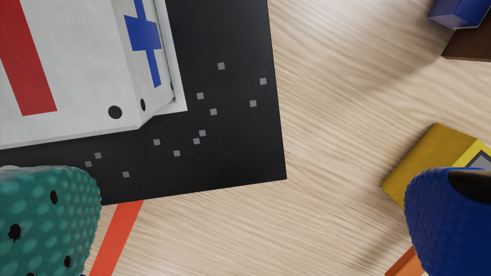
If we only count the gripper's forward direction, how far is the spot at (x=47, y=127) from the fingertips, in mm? about 8 mm
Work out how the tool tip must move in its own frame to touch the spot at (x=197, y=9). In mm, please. 19 mm left, 45 mm up, 52 mm forward
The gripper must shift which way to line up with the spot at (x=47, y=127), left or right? left
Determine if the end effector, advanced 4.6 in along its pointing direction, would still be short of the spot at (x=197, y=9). nope
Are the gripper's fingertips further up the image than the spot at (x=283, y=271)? yep
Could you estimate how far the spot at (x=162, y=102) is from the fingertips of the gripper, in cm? about 4.7 cm
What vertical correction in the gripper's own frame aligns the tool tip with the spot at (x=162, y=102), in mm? 15 mm up
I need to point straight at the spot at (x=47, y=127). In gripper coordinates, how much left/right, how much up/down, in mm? 52 mm left, 14 mm up
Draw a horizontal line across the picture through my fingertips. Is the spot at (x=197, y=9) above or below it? above
